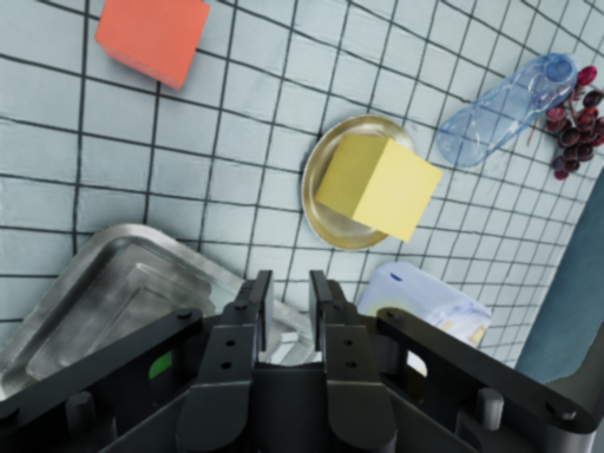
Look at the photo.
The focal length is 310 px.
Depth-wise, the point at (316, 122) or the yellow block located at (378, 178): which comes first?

Closer: the yellow block located at (378, 178)

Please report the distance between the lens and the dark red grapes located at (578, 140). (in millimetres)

409 mm or so.

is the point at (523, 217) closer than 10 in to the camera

nope

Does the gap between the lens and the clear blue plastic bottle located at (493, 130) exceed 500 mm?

nope

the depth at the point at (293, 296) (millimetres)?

Somewhere near 337 mm.

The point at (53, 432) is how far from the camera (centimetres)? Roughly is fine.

7 cm, roughly.

